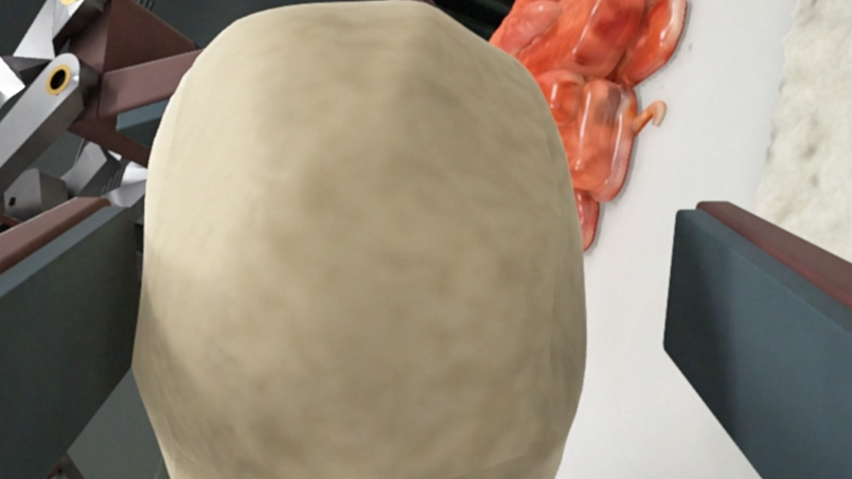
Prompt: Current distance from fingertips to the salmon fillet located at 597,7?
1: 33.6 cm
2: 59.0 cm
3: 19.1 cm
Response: 1

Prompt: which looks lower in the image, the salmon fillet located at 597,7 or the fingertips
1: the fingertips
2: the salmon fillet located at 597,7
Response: 1

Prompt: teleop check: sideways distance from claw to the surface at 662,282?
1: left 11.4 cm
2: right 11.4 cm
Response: 2

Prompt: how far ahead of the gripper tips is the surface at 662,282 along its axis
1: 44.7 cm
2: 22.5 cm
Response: 2

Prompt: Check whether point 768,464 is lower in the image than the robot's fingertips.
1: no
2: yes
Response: 2

